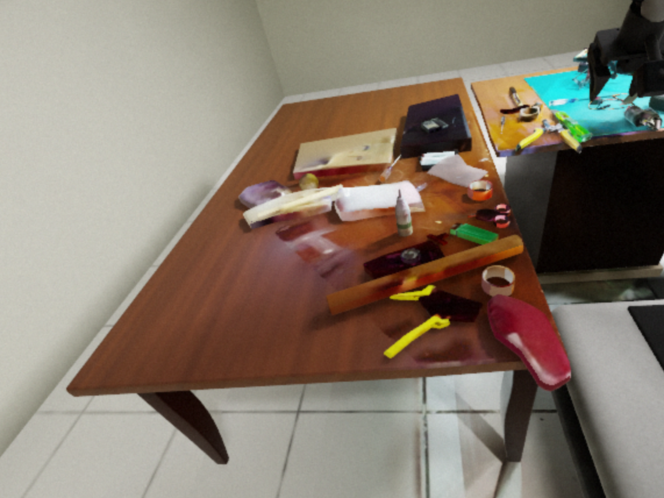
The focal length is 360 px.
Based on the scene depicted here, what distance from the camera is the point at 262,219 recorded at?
2.417 ft

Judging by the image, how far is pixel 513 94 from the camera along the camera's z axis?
95.6cm

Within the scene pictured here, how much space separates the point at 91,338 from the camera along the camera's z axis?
124.4 cm

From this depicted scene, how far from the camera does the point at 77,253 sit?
124.2cm

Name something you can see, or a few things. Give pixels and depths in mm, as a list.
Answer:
- dark rectangular slab (419, 137): 849 mm
- beige rectangular slab (318, 158): 913 mm
- grey electric motor (654, 121): 659 mm
- long brown bar (413, 276): 495 mm

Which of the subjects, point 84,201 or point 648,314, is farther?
point 84,201

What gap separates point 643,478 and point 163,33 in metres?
2.153

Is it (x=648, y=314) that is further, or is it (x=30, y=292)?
(x=30, y=292)

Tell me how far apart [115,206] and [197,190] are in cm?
49.0

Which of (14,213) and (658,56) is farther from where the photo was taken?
(14,213)

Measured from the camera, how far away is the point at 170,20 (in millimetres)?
1821

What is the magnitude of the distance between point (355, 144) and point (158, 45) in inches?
49.69

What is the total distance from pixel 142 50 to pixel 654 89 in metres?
1.754

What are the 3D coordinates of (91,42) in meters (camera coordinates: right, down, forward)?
(-0.791, -0.689, 1.400)

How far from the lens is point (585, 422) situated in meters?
0.520

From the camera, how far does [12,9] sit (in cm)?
116.9

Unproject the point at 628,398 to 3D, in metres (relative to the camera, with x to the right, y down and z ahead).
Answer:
(0.474, 0.237, 0.501)

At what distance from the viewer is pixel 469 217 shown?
60.9cm
